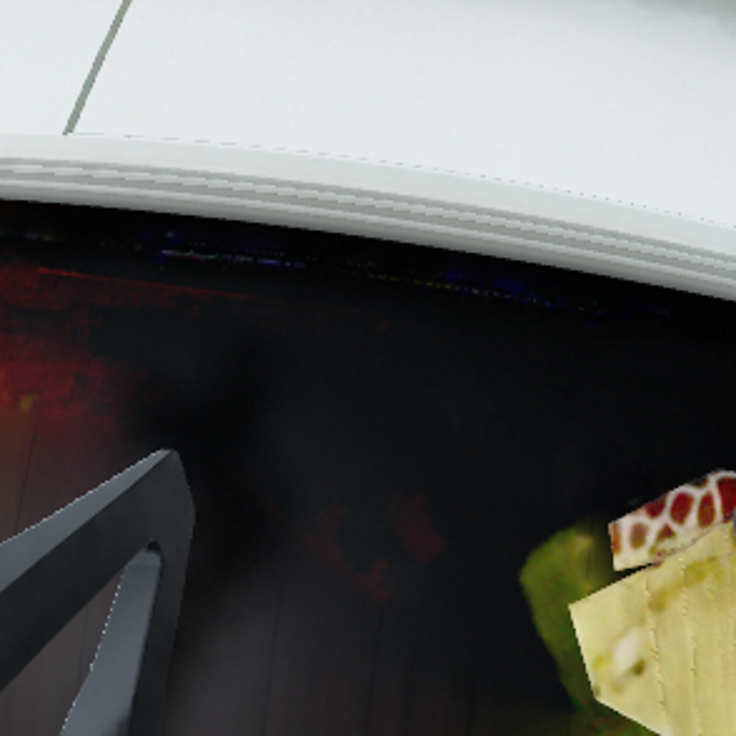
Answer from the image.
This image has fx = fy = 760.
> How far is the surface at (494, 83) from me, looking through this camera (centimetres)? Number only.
31.0
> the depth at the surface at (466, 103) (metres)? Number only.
0.307
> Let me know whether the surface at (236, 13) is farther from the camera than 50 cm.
nope
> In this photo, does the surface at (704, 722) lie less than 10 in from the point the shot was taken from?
nope
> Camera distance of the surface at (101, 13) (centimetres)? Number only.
33.1
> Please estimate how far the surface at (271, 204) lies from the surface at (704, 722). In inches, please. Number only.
22.9
